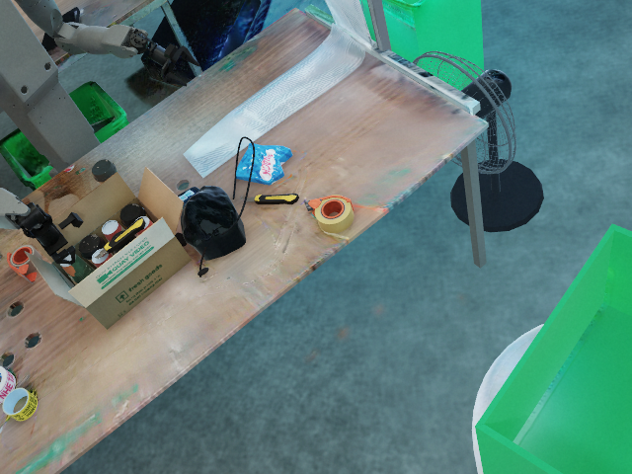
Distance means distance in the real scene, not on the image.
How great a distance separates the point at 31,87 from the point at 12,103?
0.114m

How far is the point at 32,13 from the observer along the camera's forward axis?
8.188 feet

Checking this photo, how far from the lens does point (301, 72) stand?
263.9 cm

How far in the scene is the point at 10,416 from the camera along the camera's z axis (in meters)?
2.022

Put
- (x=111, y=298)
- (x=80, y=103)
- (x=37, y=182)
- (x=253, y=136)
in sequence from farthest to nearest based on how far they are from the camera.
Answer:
(x=80, y=103) > (x=37, y=182) > (x=253, y=136) > (x=111, y=298)

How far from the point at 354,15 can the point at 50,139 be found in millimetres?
1216

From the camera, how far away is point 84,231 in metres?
2.216

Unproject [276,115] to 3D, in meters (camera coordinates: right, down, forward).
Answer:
(-0.142, -0.445, 2.527)

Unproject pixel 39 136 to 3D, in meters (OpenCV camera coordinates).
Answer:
(-1.025, -0.372, 2.571)

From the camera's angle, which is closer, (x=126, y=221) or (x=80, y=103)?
(x=126, y=221)

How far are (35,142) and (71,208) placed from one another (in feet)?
2.176

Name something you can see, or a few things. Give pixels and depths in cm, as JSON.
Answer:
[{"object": "bubble wrap strip", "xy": [252, 123], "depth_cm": 253.3}, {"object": "tape dispenser", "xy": [342, 220], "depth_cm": 212.1}, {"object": "black pouch", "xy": [205, 232], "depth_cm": 216.7}, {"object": "hanging bubble wrap", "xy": [342, 12], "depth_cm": 258.3}]

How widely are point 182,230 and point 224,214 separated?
0.588 ft

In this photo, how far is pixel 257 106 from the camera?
2.580 meters

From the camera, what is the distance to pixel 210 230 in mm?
2168

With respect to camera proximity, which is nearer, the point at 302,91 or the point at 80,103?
the point at 302,91

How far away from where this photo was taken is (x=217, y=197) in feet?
7.402

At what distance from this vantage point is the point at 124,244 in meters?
2.152
